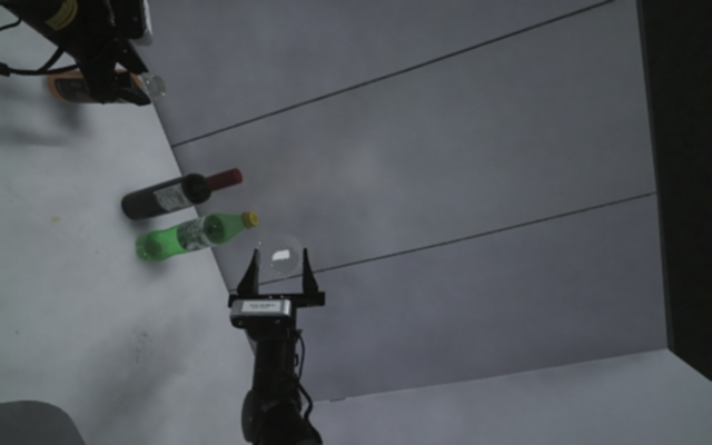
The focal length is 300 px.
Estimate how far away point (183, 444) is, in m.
0.579
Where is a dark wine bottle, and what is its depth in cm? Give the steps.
Pixel: (134, 201)
Opposite edges: (122, 210), (229, 178)
Span in the image = sqrt((229 - 122)**2 + (210 - 178)**2) = 112 px
True span ~ 22.2 cm
Depth = focal length * true span / span in the image = 300 * 22.2 / 112 = 59.5 cm
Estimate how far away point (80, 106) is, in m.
0.554
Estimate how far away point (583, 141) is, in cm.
65.1
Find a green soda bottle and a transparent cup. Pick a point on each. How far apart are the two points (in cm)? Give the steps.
Green soda bottle: at (191, 237), depth ~ 56.3 cm
Transparent cup: at (288, 254), depth ~ 56.4 cm
Offset across the image ~ 18.4 cm
Depth offset = 56.4 - 56.3 = 0.1 cm
Total distance = sqrt(offset across the image**2 + depth offset**2) = sqrt(18.4**2 + 0.1**2) = 18.4 cm
